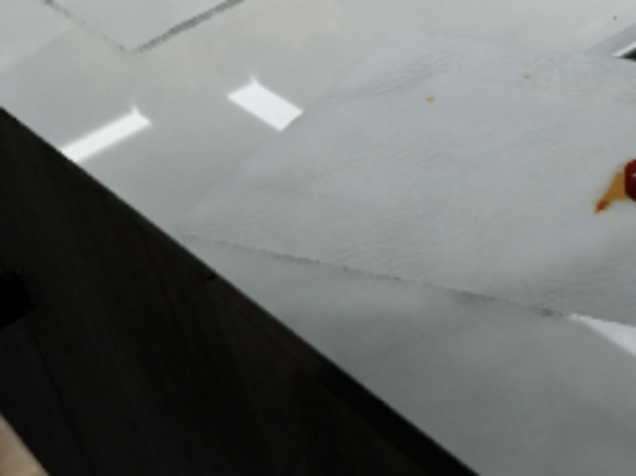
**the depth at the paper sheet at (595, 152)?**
Somewhere near 86.2 cm.

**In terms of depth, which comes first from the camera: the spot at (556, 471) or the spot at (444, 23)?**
Should be the spot at (556, 471).

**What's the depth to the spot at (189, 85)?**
I'd say 102.5 cm.

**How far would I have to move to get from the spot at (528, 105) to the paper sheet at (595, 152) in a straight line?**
It's about 5.9 cm.

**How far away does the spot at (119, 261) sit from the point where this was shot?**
Estimated at 107.0 cm.

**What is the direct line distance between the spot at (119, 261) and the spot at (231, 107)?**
Around 12.6 cm.

